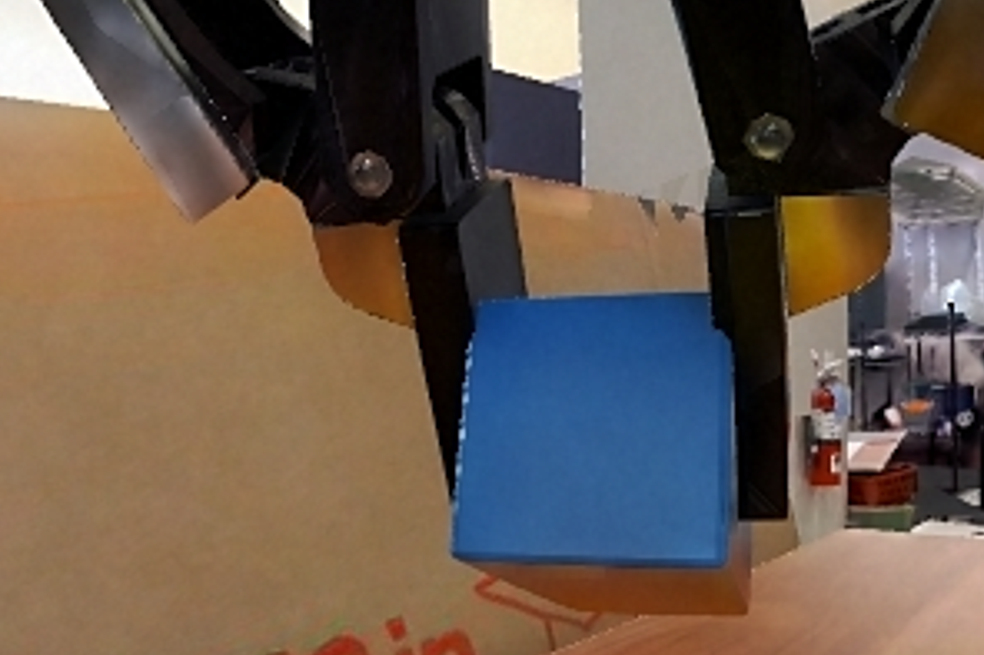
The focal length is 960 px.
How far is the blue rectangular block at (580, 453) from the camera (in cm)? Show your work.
Real size ~ 2.8 cm
Endpoints: (458, 453), (734, 453)
Size in the image = 734 - 458 = 276 px
Depth = focal length * real size / size in the image = 960 * 2.8 / 276 = 9.7 cm
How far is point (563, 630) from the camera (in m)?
0.310
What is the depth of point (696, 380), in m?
0.094
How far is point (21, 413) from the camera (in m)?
0.208
